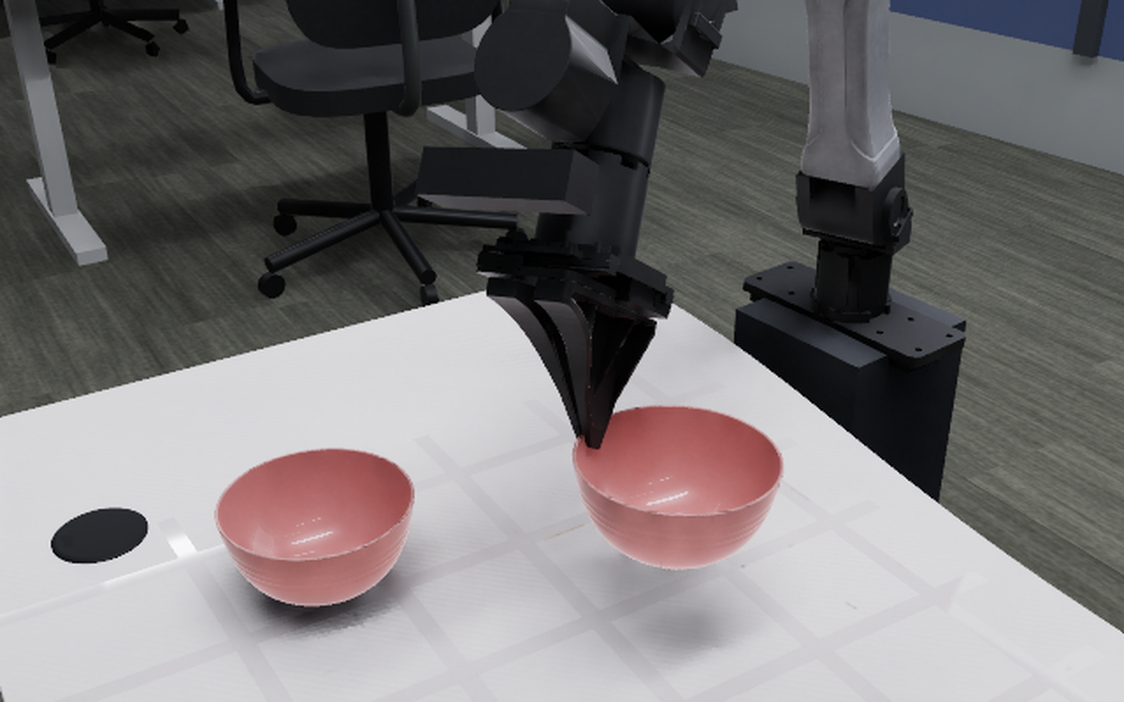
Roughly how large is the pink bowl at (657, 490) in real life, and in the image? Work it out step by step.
Real size ~ 10.6 cm
Edge pixels: (578, 487), (778, 487)
Size in the image = 778 - 578 = 200 px
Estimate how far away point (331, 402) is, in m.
0.961
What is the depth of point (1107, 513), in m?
2.019
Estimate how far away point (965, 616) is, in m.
0.731
